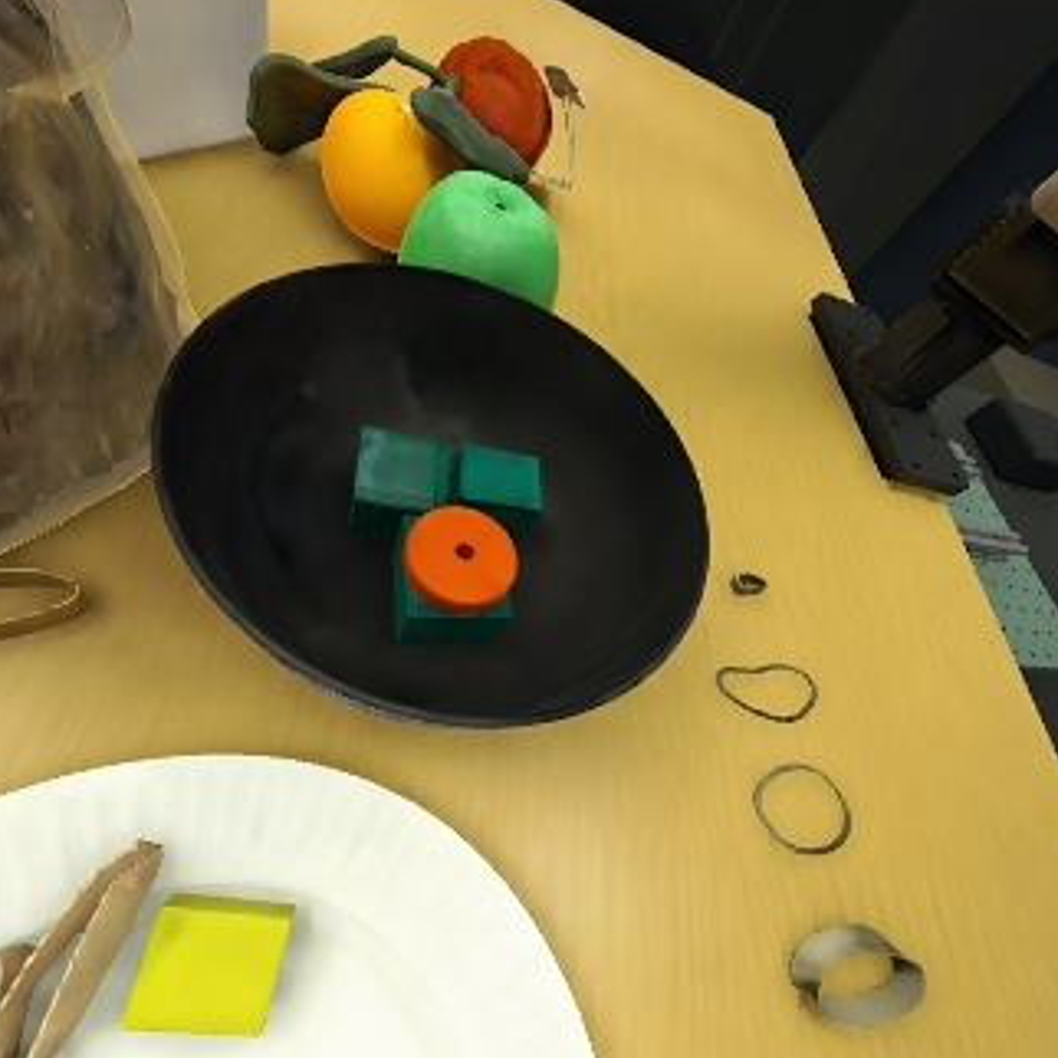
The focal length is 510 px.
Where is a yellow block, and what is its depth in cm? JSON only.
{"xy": [208, 977], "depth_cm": 12.5}
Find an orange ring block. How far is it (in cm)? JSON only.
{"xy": [455, 547], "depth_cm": 17.0}
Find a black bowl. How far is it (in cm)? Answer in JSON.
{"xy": [303, 412], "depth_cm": 19.7}
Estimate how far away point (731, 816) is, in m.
0.210
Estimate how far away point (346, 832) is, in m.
0.148
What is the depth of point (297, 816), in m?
0.145
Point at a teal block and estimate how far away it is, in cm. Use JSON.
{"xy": [395, 484], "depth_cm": 18.7}
